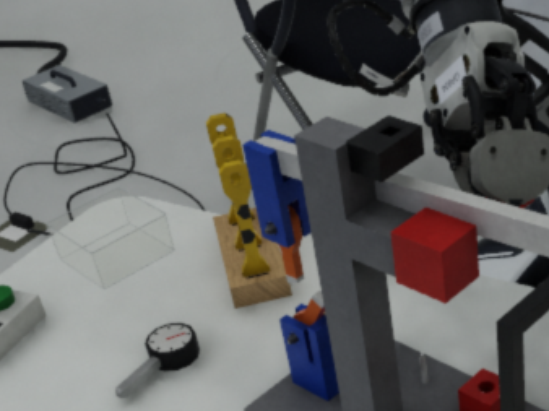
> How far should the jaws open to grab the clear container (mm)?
118mm
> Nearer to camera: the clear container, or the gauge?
the gauge
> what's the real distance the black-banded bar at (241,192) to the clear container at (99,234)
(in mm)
249mm
